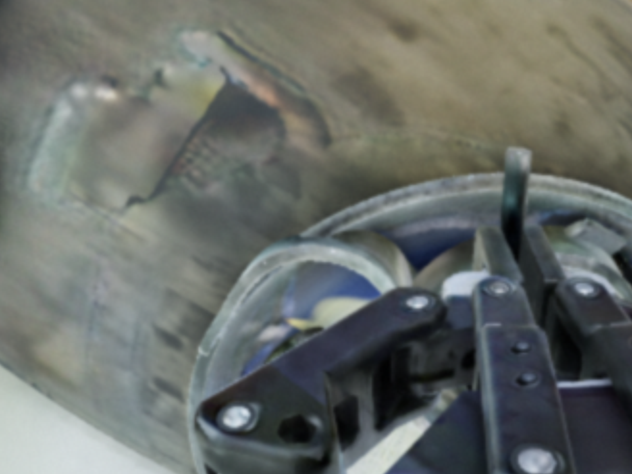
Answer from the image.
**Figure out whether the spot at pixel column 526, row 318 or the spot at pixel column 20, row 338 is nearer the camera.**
the spot at pixel column 526, row 318

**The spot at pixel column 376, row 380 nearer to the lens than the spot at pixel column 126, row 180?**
yes

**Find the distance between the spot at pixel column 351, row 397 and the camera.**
approximately 10.8 centimetres

